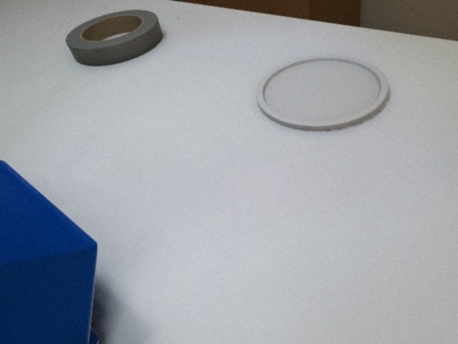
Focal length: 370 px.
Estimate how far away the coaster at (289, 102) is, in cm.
27.7
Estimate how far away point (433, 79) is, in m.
0.28
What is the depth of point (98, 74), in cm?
35.5
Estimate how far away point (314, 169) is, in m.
0.23
